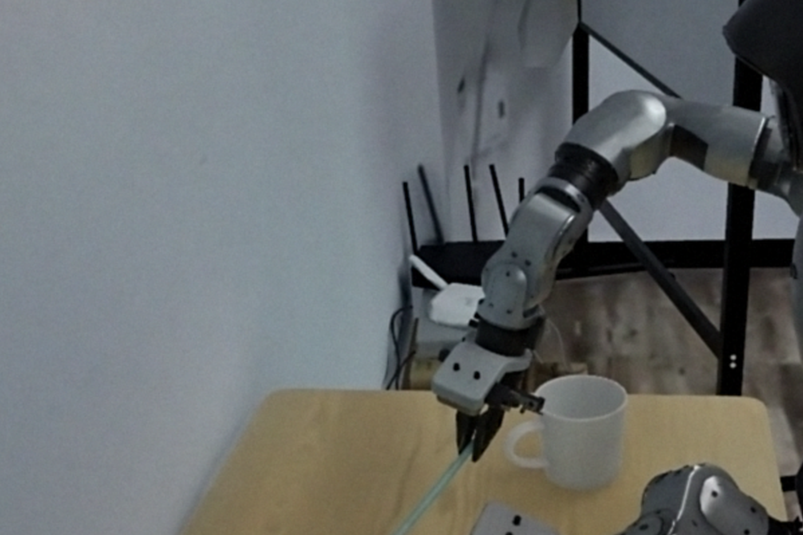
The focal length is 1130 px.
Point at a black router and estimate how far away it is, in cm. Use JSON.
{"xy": [463, 264], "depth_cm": 256.6}
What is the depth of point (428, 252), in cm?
264.5
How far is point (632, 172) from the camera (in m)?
1.050
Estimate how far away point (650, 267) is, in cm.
259.1
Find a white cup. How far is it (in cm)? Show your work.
Position in the image: (582, 432)
Edges: (559, 485), (569, 375)
Size in the image = √((569 - 559)² + (485 - 375)²) = 110 px
Actual size ≈ 11.9 cm
Depth = focal length × actual size / size in the image = 1130 × 11.9 / 110 = 122.2 cm
